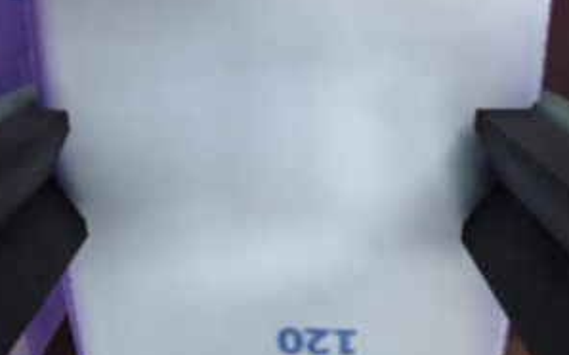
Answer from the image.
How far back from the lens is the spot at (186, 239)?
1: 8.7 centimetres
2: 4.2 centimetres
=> 1: 8.7 centimetres
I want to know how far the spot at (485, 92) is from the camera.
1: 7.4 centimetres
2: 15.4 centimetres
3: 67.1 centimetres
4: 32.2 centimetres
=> 1: 7.4 centimetres
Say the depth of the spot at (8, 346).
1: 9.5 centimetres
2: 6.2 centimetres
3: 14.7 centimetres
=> 2: 6.2 centimetres
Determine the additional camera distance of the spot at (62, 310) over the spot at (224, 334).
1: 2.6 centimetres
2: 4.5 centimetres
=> 1: 2.6 centimetres
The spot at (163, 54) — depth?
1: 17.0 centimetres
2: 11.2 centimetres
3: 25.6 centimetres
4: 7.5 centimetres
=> 4: 7.5 centimetres
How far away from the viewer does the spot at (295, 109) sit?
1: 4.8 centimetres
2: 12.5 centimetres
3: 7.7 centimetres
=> 3: 7.7 centimetres
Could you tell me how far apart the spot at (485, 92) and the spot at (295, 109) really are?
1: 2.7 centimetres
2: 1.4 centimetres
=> 1: 2.7 centimetres
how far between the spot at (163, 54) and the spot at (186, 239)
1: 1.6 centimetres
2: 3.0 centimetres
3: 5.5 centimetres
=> 2: 3.0 centimetres
